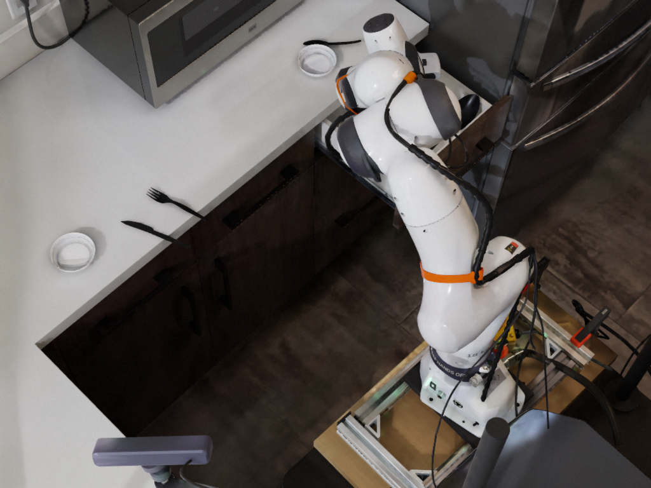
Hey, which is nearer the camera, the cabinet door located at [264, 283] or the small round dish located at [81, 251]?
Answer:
the small round dish
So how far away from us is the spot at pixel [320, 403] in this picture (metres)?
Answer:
~2.89 metres
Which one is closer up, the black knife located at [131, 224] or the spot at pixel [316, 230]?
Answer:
the black knife located at [131, 224]
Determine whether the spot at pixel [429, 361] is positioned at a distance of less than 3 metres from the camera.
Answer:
yes
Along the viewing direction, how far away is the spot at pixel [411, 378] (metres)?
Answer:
~2.08 metres
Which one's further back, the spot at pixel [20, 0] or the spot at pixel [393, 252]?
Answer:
the spot at pixel [393, 252]
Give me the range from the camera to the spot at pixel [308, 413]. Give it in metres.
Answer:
~2.87 metres
